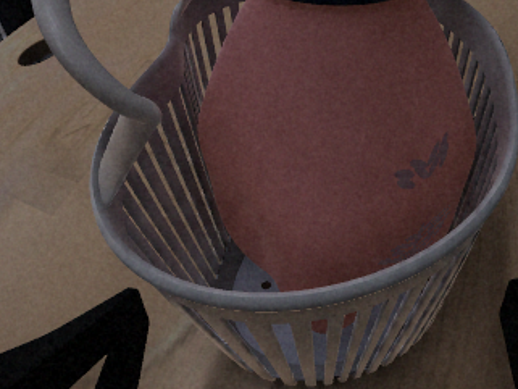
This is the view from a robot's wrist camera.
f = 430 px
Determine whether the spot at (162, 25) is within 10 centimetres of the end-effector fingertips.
no

